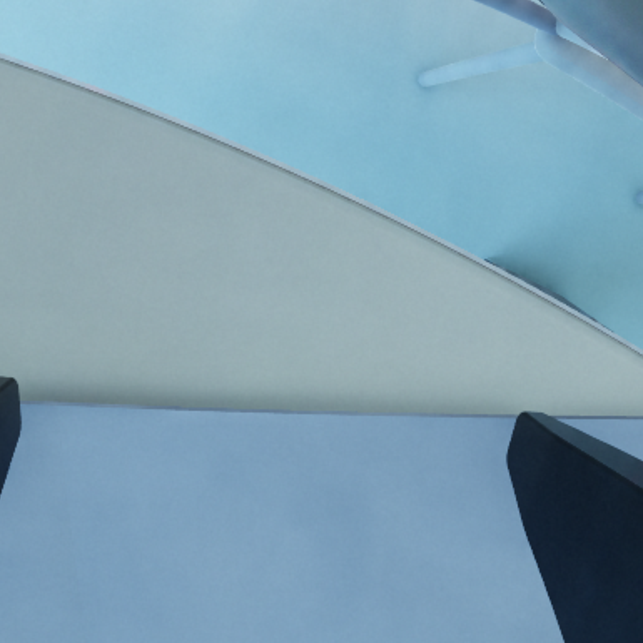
Q: As the gripper's camera sees it, which way, up or down, to aim at the surface at (590, 9)? Return JSON.
A: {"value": "up"}
Q: From the fingertips, how far forward (along the gripper axis) is the surface at (590, 9) (cm)? Return JSON.
A: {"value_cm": 10.1}
Q: How far left or right should I steer the arm to line up with the surface at (590, 9) (cm)? Return JSON. Positive means right.
A: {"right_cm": 10.3}
